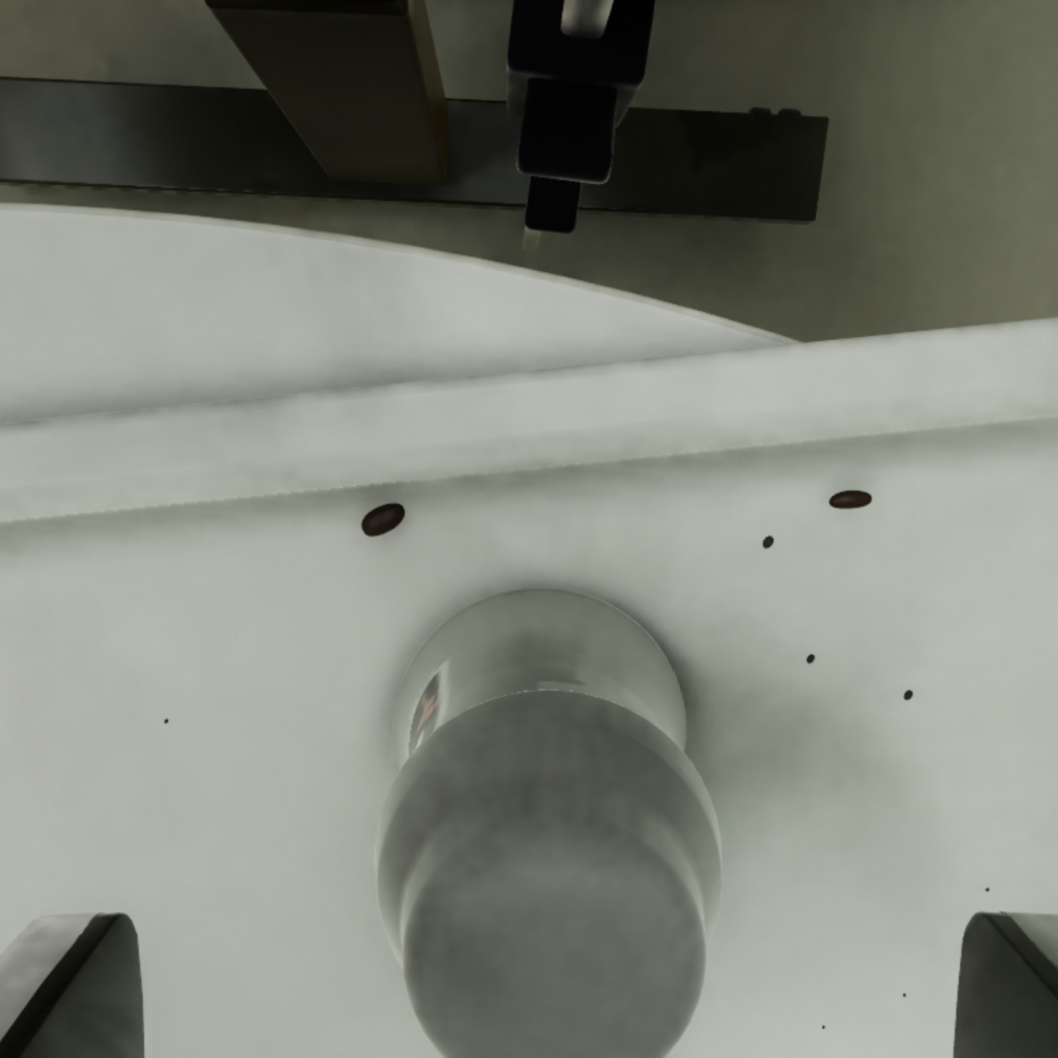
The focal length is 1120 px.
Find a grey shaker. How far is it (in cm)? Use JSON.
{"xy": [568, 877], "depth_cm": 9.9}
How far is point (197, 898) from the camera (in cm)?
17.5
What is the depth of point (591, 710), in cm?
11.9
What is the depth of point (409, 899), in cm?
10.6
